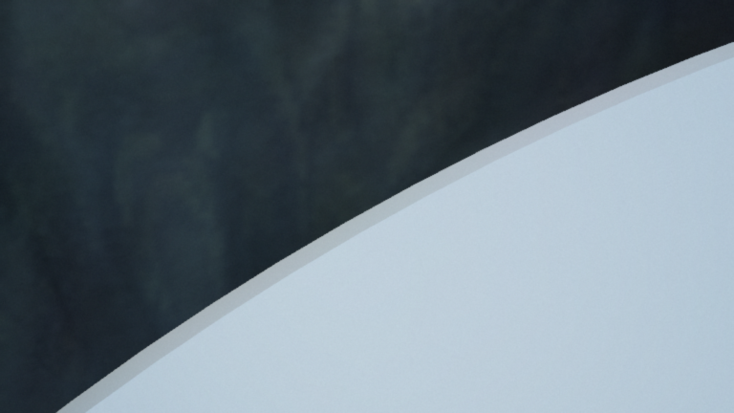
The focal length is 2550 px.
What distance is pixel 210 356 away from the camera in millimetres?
363

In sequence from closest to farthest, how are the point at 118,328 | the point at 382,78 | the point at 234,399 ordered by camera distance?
the point at 234,399
the point at 382,78
the point at 118,328

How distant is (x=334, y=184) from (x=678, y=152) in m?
0.566

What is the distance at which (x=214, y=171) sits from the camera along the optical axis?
0.911 m

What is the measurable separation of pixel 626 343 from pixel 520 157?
33 millimetres

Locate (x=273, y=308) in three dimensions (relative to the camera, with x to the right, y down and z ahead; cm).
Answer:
(-1.3, 1.5, 36.7)

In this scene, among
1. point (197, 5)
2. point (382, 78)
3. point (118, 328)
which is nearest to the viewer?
point (197, 5)

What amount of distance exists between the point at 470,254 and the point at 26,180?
52.6 centimetres

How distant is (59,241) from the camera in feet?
3.011

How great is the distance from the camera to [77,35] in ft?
2.684

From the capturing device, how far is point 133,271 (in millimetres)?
943

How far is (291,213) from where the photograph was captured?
0.946m

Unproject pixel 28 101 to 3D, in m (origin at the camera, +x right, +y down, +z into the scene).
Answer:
(-0.111, -0.034, 0.838)

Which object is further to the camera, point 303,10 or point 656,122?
point 303,10

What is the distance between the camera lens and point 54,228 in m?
0.909

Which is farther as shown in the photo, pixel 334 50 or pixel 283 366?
pixel 334 50

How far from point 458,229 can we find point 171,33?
46.5cm

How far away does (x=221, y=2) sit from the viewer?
2.695 feet

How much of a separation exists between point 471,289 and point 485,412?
19mm

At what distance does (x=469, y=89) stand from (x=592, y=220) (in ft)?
1.773

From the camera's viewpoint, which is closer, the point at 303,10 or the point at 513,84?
the point at 303,10

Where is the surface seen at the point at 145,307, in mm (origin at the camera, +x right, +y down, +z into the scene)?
(-84, 38, 969)

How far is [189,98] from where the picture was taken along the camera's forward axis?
0.861 meters
